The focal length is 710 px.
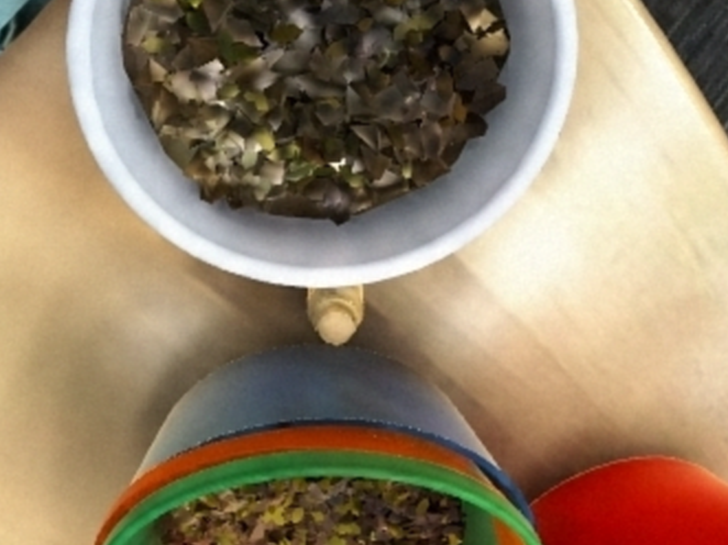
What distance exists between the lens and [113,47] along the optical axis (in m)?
0.115

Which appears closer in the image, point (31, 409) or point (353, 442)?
point (353, 442)

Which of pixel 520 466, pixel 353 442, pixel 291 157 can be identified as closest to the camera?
pixel 291 157

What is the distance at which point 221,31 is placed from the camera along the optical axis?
0.373 ft

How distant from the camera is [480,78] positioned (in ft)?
0.406

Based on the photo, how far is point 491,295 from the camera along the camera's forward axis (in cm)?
19.5

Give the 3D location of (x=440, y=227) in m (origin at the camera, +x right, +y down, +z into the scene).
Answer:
(0.014, -0.008, 0.125)

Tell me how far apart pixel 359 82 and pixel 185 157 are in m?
0.037

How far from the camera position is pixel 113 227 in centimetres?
17.5

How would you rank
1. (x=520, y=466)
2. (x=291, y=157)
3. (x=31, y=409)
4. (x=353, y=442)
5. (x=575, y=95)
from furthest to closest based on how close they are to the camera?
(x=520, y=466) → (x=31, y=409) → (x=575, y=95) → (x=353, y=442) → (x=291, y=157)

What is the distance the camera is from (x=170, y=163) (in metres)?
0.130

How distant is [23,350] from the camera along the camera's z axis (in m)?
0.189

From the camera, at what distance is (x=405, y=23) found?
0.375ft

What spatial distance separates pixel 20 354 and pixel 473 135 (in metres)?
0.143

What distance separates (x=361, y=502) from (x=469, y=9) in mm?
135

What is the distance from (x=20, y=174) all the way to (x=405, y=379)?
11.3cm

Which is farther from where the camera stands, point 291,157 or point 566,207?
point 566,207

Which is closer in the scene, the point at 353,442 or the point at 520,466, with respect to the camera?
the point at 353,442

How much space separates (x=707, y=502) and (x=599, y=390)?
0.050 meters

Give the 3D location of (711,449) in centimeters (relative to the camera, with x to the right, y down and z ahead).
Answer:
(12.9, 6.2, 23.4)

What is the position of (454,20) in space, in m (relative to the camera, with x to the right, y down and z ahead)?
(0.016, -0.044, 0.118)

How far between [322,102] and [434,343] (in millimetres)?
99

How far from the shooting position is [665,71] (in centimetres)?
16.8
